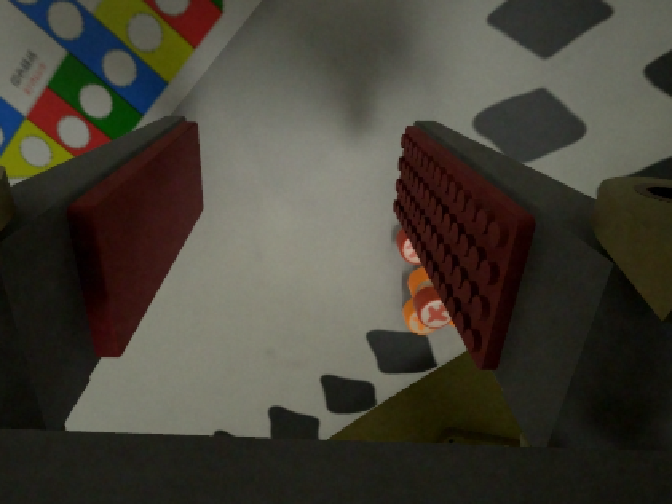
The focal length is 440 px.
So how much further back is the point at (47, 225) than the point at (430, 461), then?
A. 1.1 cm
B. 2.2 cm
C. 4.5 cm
B
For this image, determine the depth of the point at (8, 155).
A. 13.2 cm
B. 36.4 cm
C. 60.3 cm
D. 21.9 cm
A
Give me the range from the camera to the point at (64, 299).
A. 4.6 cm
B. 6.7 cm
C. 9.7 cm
A
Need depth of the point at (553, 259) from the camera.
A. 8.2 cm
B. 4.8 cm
B
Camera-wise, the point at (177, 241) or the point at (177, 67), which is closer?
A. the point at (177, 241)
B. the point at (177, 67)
A
